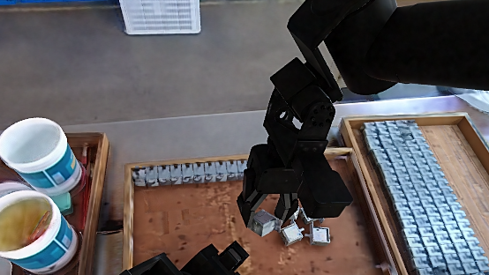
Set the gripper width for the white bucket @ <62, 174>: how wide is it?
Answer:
around 12.0 centimetres
